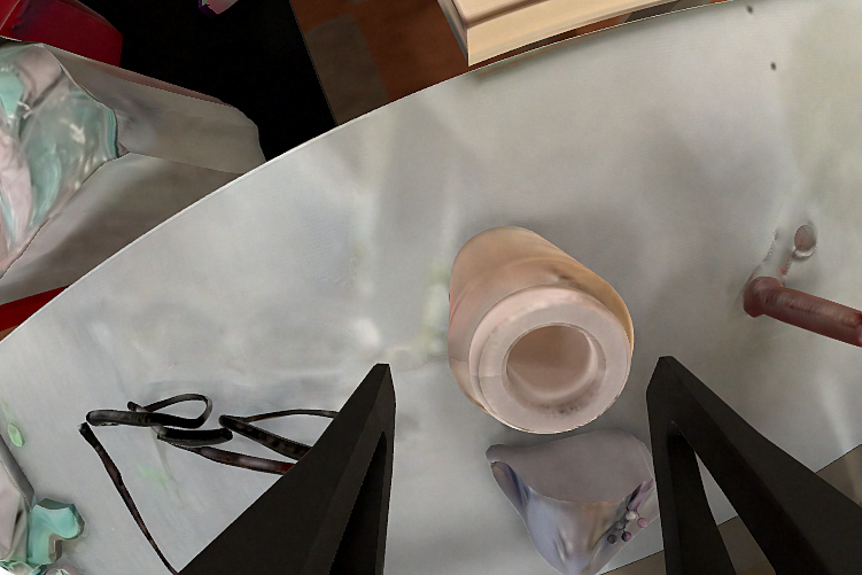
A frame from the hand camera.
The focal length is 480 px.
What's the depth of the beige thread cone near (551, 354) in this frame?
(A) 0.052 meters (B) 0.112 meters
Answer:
(B)
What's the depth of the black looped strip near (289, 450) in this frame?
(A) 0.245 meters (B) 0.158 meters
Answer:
(B)
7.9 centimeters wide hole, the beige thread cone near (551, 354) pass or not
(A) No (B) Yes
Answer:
(B)
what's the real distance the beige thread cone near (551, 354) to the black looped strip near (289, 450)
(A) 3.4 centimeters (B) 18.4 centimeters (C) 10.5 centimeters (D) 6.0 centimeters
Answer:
(C)
